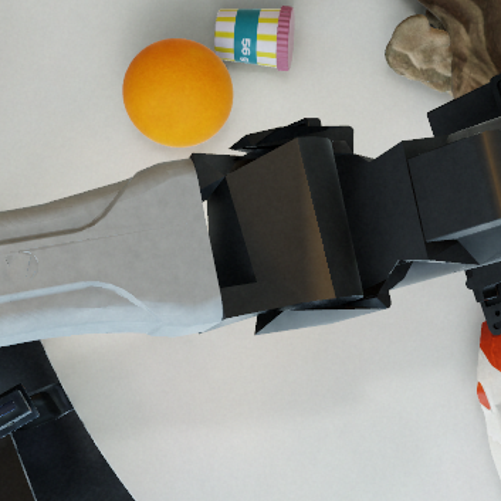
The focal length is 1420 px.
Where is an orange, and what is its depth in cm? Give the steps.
Pixel: (166, 83)
Opposite edges: (122, 92), (234, 92)
Size in pixels = 234 − 122 = 112 px
Actual size ≈ 7.2 cm
Distance = focal length × actual size / size in pixels = 1420 × 7.2 / 112 = 91.3 cm
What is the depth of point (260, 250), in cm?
55.4
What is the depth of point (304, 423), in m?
0.94
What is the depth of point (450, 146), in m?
0.56
